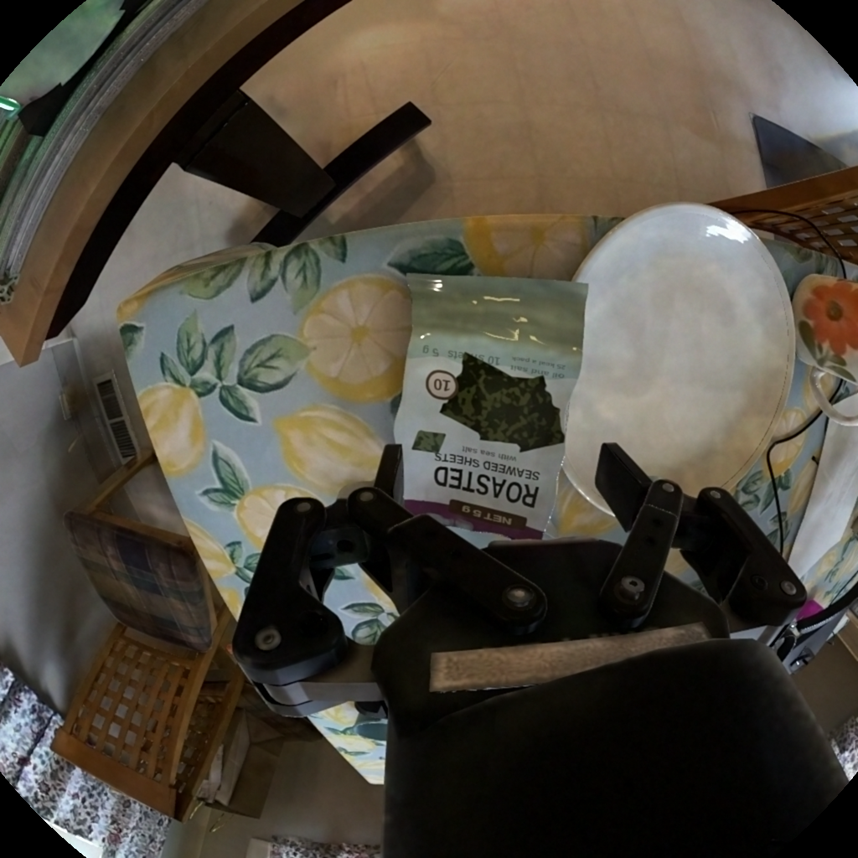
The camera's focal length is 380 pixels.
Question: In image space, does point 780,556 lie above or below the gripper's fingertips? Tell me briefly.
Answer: In the 2D image, point 780,556 is below the gripper's fingertips.

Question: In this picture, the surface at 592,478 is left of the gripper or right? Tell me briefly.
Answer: Right.

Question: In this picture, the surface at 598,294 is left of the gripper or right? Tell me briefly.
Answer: Right.

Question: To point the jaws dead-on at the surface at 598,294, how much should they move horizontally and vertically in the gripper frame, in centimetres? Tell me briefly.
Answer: It's 6.4 centimeters right and 6.8 centimeters up.

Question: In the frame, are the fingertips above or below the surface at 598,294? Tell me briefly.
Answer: The fingertips appear below the surface at 598,294 in the frame.

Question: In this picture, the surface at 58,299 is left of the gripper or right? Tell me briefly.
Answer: Left.

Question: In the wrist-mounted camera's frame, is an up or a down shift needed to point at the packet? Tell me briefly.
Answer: Direction: up.

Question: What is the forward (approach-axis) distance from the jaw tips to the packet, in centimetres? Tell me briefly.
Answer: About 1.2 centimeters.

